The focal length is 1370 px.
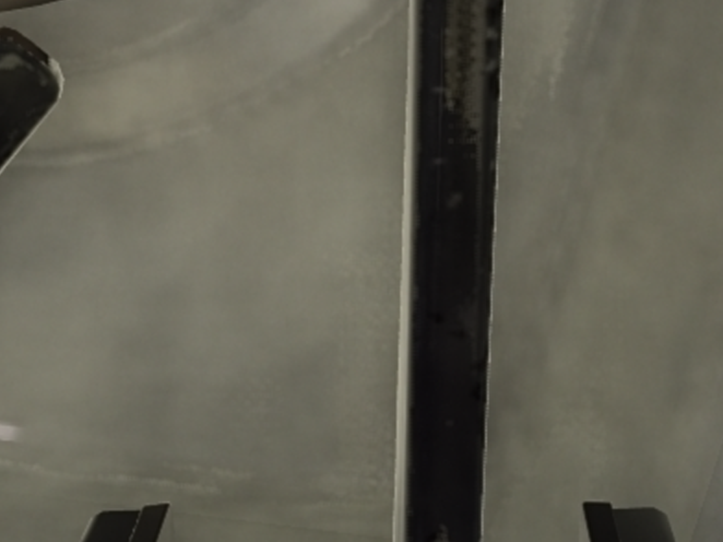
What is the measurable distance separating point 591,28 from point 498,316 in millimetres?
38

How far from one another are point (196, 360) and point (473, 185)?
71mm

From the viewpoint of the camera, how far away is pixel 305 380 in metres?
0.173

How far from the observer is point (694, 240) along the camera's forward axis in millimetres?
158

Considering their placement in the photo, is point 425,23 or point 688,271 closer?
point 425,23

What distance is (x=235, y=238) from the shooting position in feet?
0.544

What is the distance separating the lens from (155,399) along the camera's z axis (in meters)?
0.171

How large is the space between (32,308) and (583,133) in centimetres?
7.0

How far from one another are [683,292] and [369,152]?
0.041m

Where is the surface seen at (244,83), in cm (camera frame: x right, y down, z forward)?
(-1.3, -2.2, 15.8)

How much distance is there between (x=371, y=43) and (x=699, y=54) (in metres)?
0.038

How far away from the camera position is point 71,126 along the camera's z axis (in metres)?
0.156

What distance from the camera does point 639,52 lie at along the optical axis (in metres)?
0.161

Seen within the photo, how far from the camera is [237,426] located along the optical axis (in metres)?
0.173

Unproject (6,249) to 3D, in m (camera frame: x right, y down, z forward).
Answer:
(-0.041, -0.002, 0.162)

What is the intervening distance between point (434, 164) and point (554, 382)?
0.072 meters

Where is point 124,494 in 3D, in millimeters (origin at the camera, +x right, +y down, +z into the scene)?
(-29, 28, 171)

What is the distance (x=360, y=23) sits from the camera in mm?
160

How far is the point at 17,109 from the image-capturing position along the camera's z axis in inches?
3.94
